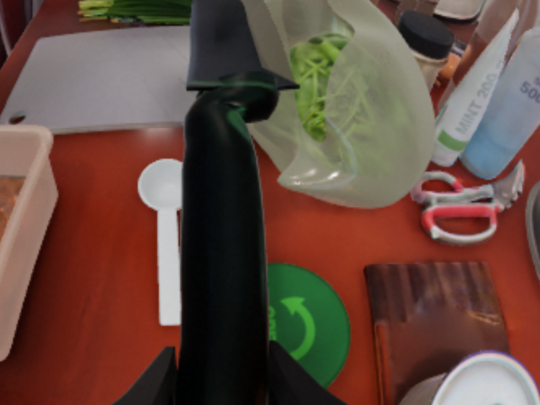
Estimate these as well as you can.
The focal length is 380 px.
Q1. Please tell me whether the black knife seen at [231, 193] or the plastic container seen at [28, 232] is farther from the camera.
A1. The plastic container

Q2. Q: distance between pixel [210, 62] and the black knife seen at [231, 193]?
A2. 8.2 cm

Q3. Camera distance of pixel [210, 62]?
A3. 17.4 cm

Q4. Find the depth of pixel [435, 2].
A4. 50.4 cm

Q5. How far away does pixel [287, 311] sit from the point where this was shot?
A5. 25.3 cm

